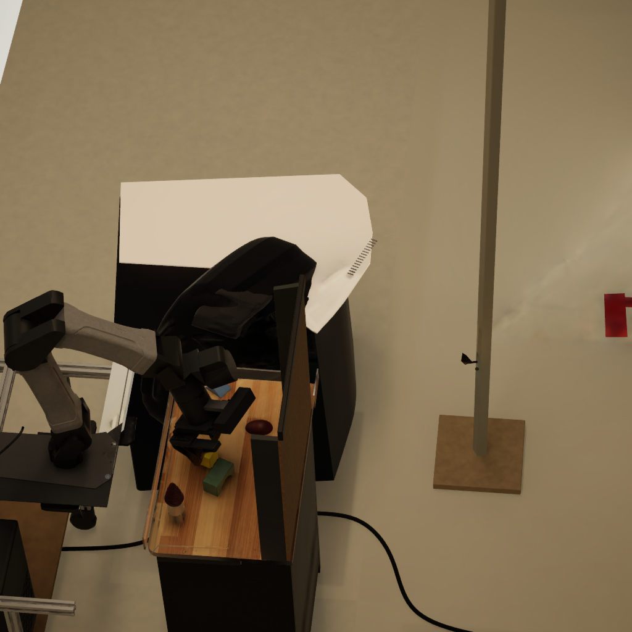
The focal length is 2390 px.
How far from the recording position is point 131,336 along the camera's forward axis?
4048mm

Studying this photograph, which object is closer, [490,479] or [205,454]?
[205,454]

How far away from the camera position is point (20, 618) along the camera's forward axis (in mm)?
4382

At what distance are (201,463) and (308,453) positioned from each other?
214mm

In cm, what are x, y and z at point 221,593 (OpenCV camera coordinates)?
(-16.8, 49.5, 426.1)

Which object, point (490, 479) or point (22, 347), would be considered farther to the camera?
point (490, 479)

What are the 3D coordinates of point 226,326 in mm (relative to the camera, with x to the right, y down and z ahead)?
(-165, 19, 4428)

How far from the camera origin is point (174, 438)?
4214 mm

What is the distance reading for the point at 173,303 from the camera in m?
4.439

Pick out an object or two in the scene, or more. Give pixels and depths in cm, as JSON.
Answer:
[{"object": "green arch block", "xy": [221, 469], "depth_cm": 425.1}]

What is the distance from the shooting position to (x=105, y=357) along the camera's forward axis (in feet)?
13.280

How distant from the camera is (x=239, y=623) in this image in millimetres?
4333

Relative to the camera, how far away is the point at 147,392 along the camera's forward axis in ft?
15.131

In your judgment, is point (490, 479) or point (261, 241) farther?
point (490, 479)

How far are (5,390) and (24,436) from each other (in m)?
0.133

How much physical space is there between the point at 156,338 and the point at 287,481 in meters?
0.336

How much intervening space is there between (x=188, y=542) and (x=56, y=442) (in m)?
0.291

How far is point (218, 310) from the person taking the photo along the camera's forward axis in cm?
441.3
